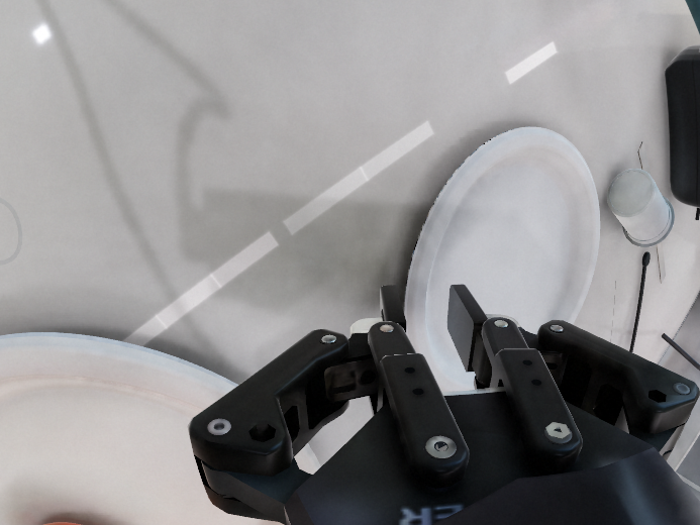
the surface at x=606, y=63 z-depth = 0.211m
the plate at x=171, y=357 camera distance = 0.133m
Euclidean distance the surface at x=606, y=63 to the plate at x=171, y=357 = 0.304m
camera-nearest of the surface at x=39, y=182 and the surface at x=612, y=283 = the surface at x=39, y=182
